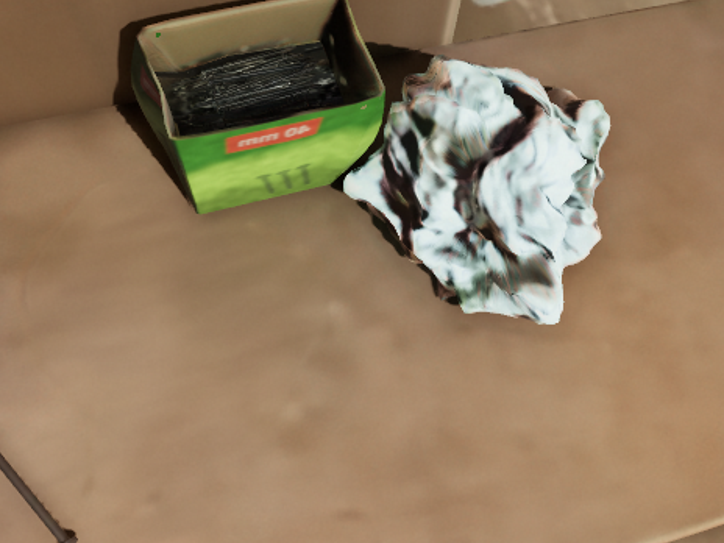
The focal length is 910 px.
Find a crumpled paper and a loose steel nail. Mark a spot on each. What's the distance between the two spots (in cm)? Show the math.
Crumpled paper: pixel (501, 181), depth ≈ 35.4 cm
Loose steel nail: pixel (55, 529), depth ≈ 32.3 cm
Difference across the image ≈ 20.3 cm
Depth difference = 35.4 - 32.3 = 3.1 cm
Straight-line distance = sqrt(difference across the image^2 + depth difference^2) = sqrt(20.3^2 + 3.1^2) = 20.5 cm
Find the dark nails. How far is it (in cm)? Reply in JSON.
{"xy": [202, 116], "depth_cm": 34.1}
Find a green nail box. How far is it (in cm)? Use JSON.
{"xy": [281, 164], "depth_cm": 35.7}
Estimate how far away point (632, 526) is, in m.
0.355
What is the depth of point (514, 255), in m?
0.356
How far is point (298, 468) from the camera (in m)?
0.347
